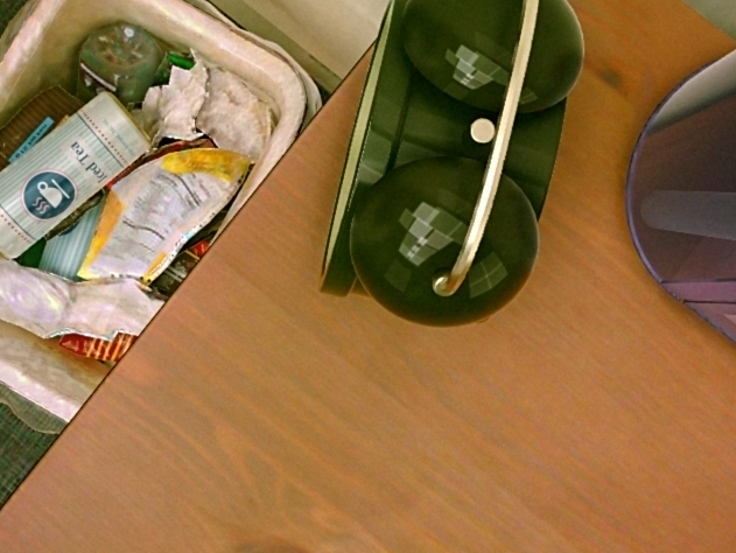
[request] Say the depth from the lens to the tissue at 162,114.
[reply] Approximately 721 mm
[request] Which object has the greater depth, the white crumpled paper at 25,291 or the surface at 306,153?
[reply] The white crumpled paper at 25,291
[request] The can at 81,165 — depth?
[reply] Approximately 662 mm
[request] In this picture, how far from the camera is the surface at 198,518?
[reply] Approximately 326 mm
